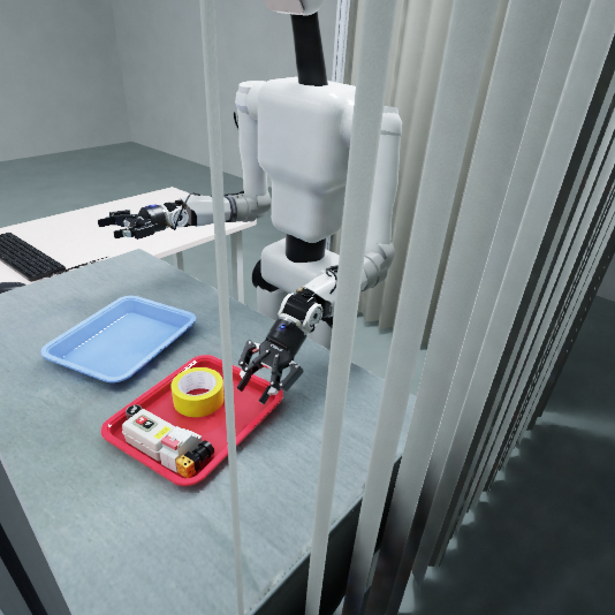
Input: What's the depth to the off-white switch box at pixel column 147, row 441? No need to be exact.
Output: Approx. 88 centimetres
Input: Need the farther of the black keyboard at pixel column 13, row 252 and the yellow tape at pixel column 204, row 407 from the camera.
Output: The black keyboard
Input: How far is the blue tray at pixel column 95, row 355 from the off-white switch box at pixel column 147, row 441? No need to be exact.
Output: Approx. 39 centimetres
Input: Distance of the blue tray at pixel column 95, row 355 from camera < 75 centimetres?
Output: Nope
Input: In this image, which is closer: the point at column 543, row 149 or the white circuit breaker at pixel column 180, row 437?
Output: The point at column 543, row 149
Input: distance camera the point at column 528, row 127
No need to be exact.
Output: Approx. 64 centimetres
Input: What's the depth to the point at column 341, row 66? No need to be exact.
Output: Approx. 219 centimetres
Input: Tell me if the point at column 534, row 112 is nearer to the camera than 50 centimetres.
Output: Nope
